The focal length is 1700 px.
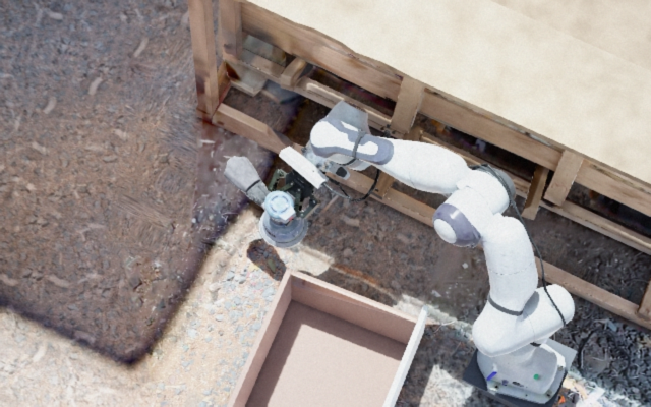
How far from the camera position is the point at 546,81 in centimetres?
387.1

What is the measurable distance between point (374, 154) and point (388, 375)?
795 mm

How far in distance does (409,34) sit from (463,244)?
0.498 metres

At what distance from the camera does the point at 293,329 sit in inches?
179.39

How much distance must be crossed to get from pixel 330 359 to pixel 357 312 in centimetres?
16.0

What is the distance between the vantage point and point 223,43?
183.91 inches

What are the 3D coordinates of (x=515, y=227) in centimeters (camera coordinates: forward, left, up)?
(384.9, -42.9, -5.4)

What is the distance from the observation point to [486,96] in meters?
3.854

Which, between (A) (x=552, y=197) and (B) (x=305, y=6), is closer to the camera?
(B) (x=305, y=6)

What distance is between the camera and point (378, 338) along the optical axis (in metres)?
4.549

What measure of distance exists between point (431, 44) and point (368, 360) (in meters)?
1.013

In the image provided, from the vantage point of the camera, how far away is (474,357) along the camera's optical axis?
434.8cm

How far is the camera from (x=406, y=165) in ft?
12.899

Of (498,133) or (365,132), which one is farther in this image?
(498,133)

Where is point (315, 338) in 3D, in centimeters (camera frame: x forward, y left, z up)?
(454.8, 2.6, -36.0)

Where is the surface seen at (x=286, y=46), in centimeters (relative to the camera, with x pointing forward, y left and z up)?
(458.7, 10.5, 42.3)

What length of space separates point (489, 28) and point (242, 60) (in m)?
1.025

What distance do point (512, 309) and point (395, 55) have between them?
2.120 feet

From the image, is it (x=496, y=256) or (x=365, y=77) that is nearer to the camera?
(x=496, y=256)

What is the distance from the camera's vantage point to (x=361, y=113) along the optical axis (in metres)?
4.166

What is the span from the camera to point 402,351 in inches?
178.61
